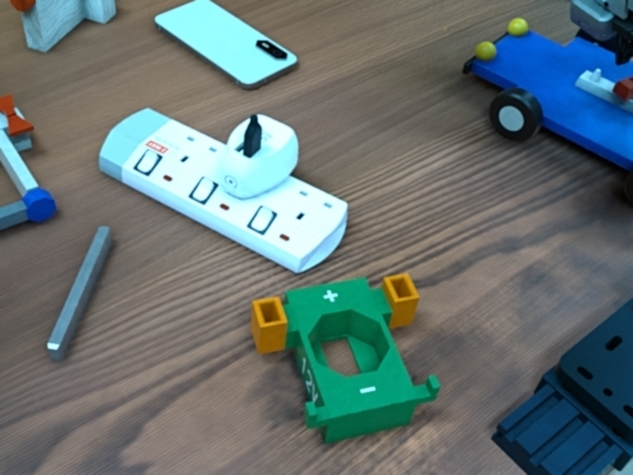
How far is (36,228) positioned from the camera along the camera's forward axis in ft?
1.921

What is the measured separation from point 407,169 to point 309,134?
0.094 metres

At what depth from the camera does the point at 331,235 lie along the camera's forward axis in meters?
0.592

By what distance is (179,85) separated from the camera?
2.380 ft

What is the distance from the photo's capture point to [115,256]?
0.573 metres

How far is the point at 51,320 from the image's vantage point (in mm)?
529

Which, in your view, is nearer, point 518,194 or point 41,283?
point 41,283

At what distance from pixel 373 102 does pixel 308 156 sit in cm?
10.5

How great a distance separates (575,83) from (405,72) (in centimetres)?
16.3

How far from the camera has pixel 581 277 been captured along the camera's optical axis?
60.2 centimetres

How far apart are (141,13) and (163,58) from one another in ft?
0.280

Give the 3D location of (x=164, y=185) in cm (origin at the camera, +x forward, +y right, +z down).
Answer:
(60.4, -11.9, -4.1)

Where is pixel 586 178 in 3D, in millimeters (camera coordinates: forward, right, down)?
(685, 240, -52)

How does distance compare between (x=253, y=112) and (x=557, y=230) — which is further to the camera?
(x=253, y=112)

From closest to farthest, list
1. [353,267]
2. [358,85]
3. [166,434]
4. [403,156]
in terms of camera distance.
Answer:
[166,434], [353,267], [403,156], [358,85]

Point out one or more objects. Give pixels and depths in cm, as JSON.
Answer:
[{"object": "white socket power strip", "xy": [293, 242], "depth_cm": 57.1}, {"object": "phone", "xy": [252, 61], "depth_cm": 74.7}, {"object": "white charger plug adapter", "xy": [269, 158], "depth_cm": 57.8}]

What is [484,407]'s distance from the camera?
1.681 feet

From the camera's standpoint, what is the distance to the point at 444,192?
656mm
